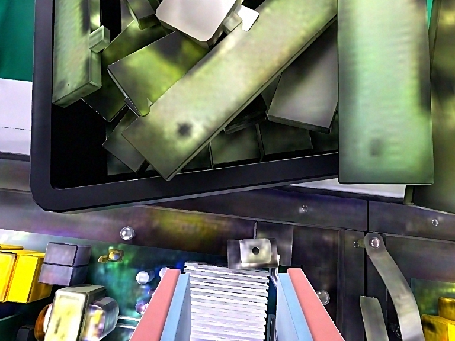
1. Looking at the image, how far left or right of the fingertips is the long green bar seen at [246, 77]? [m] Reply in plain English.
Around 0.005 m to the right.
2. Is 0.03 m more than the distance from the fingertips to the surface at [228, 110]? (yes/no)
no
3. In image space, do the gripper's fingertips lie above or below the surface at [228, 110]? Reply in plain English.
In the image, the gripper's fingertips are below the surface at [228, 110].
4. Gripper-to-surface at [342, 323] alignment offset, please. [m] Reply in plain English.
Move 0.068 m to the right and 0.070 m down to align with the surface at [342, 323].
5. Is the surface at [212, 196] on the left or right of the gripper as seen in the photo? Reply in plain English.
That's left.
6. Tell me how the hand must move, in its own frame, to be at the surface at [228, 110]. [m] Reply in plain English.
In the end effector's own frame, reaching the surface at [228, 110] takes a move of 0.001 m to the left, 0.057 m up and 0.025 m forward.
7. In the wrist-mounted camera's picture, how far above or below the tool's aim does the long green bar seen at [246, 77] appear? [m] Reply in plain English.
Moving 0.069 m up aligns it.
